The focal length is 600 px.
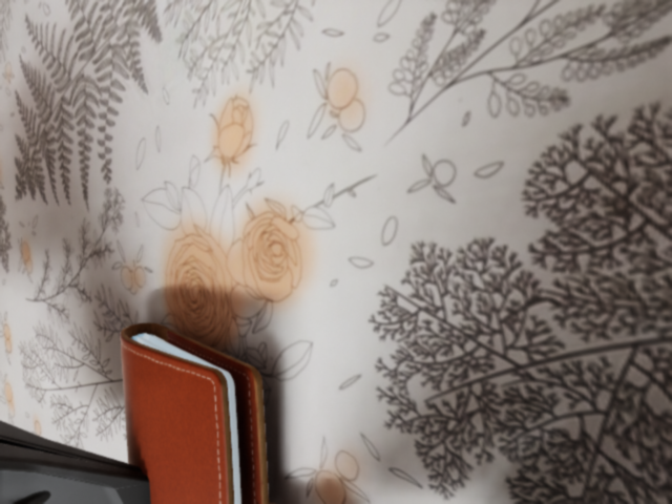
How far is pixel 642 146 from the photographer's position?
0.339 ft

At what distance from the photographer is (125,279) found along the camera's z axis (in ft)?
0.78

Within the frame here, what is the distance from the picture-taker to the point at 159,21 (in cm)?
20.2

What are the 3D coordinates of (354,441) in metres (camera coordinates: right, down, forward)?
(0.005, 0.050, 0.158)

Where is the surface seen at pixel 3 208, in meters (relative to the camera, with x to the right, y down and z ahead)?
(-0.178, -0.023, 0.323)

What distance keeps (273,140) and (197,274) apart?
5.8 centimetres

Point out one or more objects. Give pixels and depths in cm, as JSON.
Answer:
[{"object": "brown card holder", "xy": [195, 433], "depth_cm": 17.0}]

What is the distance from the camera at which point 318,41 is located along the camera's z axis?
153 millimetres

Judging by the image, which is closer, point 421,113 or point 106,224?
point 421,113

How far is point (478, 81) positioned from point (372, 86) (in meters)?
0.03

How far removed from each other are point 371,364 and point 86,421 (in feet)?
0.59

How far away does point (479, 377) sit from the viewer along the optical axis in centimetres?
13.0

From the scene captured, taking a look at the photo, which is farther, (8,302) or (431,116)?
(8,302)

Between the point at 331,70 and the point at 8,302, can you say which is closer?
the point at 331,70

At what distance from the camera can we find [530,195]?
0.12 metres

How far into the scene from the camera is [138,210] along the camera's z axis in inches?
8.84

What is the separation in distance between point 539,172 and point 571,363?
37mm

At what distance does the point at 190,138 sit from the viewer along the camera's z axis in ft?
0.64
